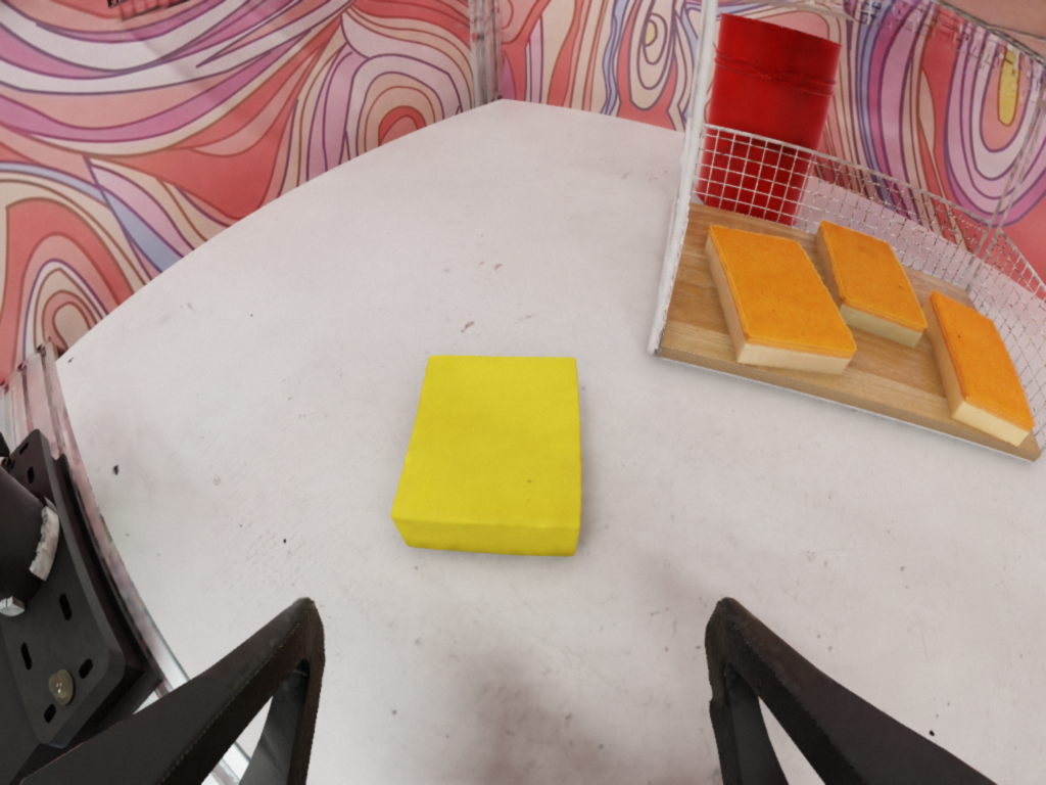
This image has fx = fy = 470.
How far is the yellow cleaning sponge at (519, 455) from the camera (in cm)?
18.0
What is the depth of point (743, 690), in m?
0.077
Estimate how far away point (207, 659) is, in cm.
14.2
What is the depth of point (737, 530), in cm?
18.0
